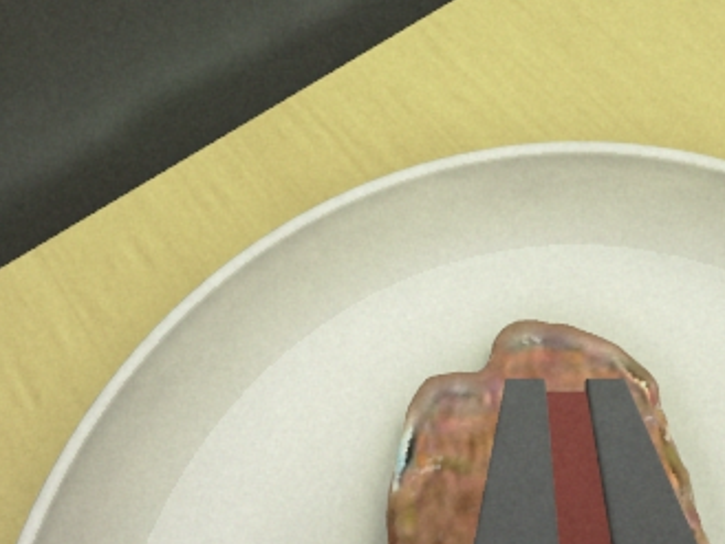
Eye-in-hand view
To center on the point at (397, 505), the arm must translate left.
In the gripper's own frame, the point at (397, 505)'s up/down displacement from the approach line is 5 cm down.
Depth-wise, along the approach, the point at (397, 505) lies in front of the fingers by 7 cm.
